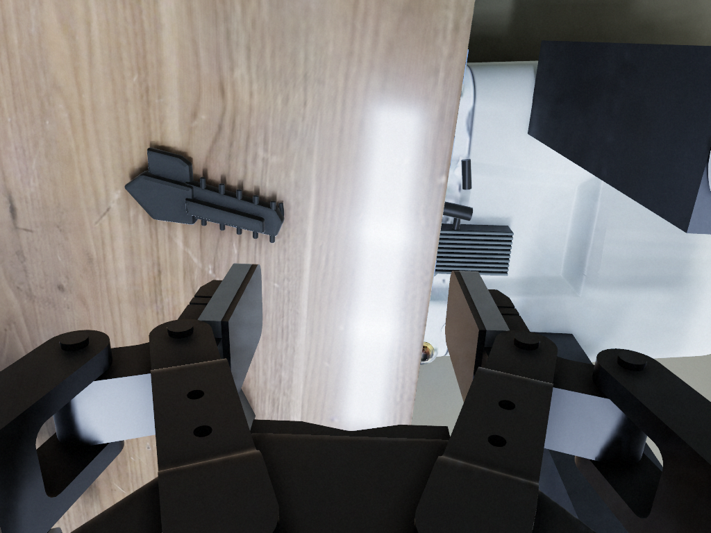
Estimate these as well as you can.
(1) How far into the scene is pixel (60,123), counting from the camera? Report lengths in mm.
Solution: About 431 millimeters
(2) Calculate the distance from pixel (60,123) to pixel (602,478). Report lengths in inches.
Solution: About 17.6 inches
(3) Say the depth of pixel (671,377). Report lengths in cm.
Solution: About 10.2 centimeters
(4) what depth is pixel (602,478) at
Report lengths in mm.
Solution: About 106 millimeters
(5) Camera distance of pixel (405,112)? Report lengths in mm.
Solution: About 422 millimeters
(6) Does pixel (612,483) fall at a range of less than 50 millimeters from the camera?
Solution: No
